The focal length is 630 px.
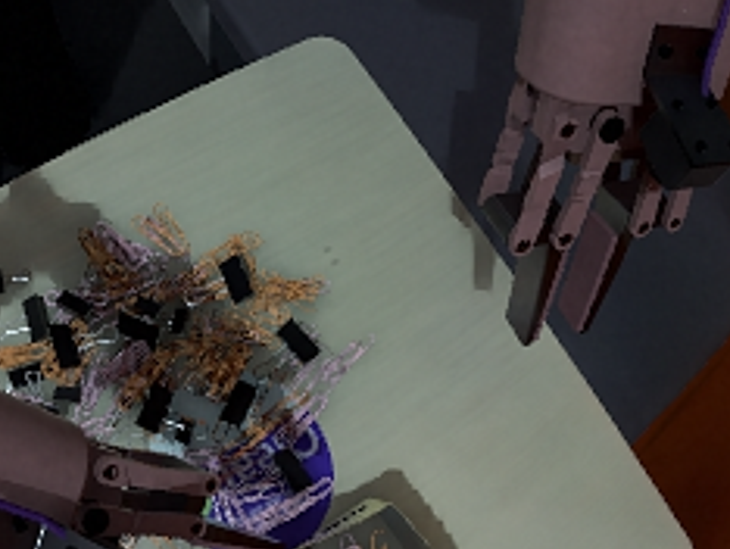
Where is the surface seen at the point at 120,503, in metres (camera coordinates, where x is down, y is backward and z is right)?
(0.083, -0.202, -0.085)

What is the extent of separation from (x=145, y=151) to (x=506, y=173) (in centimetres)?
33.3

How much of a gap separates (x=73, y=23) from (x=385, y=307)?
2.635ft

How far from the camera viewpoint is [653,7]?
164 mm

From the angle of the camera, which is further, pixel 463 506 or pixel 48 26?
pixel 48 26

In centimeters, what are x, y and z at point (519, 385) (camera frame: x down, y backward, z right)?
(8.9, -48.5, 12.1)

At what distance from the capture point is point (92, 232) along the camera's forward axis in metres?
0.437

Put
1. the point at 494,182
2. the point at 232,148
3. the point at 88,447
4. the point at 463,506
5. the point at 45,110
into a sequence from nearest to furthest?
the point at 88,447, the point at 494,182, the point at 463,506, the point at 232,148, the point at 45,110

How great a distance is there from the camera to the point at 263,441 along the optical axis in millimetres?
434

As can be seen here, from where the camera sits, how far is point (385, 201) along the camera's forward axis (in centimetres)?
50.2

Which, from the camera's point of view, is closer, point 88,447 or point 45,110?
point 88,447

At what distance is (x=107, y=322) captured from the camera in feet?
1.413

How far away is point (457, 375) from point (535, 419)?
0.244 ft

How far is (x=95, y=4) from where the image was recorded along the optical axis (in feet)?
3.076

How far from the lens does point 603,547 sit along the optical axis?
1.515ft

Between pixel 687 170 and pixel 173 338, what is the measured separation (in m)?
0.365

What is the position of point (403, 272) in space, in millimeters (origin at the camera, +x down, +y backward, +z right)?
(-1, -489, 30)

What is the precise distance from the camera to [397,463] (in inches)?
17.69

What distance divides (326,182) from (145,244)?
150 mm

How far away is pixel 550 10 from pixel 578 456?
0.400m

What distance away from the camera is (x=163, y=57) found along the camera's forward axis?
3.080 ft

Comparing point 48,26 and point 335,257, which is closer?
point 335,257

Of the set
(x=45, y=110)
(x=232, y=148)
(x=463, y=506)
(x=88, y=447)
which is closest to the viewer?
(x=88, y=447)
